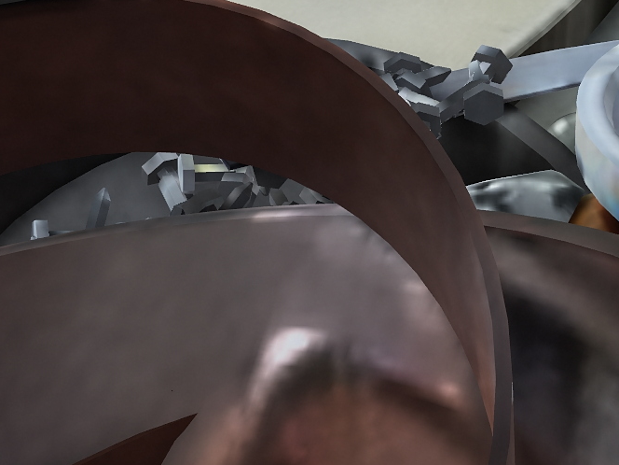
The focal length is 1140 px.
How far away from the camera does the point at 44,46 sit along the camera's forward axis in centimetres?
11.7

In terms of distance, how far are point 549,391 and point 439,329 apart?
0.050 feet

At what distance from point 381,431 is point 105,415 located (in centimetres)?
3.5

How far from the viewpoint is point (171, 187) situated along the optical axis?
0.512ft

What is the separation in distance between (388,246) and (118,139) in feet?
0.108

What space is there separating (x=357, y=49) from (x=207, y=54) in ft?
0.213

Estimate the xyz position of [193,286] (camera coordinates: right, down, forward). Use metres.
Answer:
(-0.013, 0.006, 0.127)

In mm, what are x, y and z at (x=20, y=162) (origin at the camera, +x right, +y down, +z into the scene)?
(-32, -8, 128)

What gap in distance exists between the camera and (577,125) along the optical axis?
5.86 inches

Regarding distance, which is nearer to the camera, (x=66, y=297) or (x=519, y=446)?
(x=519, y=446)

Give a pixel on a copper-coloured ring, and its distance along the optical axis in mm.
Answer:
[301,126], 112 mm

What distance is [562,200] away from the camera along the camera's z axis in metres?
0.150

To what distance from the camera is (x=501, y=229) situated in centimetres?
10.7

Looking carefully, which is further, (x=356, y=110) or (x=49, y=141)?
(x=49, y=141)

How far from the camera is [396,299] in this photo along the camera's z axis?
0.376 feet

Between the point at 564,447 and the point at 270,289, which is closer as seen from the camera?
the point at 564,447

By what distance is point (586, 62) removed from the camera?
178 millimetres

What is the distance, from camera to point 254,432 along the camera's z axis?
12.2cm
